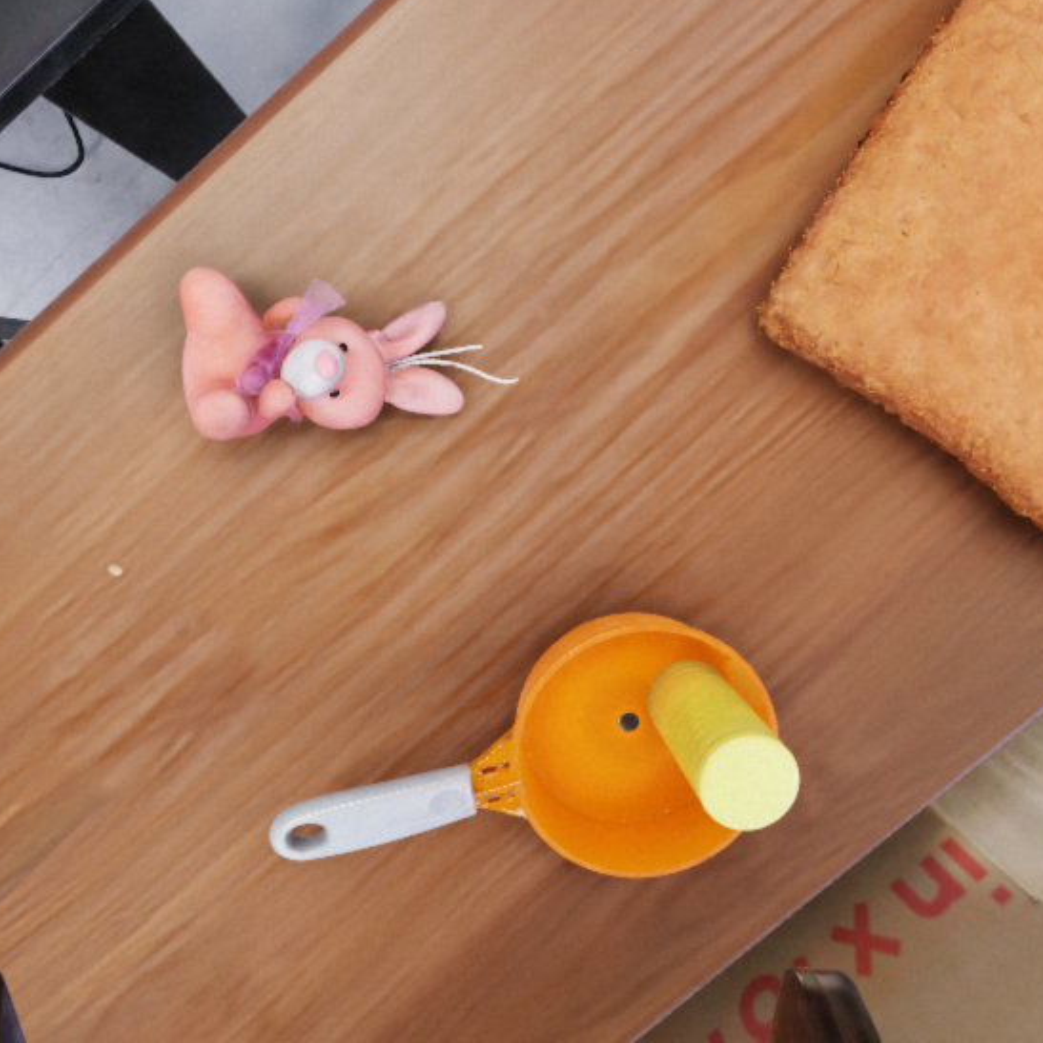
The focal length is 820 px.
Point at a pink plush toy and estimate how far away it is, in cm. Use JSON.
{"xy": [292, 378], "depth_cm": 23.8}
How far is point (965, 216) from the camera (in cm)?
25.4
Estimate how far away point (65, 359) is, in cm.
26.6
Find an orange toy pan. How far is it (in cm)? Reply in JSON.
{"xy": [542, 771], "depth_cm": 29.4}
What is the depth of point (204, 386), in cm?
23.5
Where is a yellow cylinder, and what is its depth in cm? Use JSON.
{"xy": [757, 796], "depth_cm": 23.4}
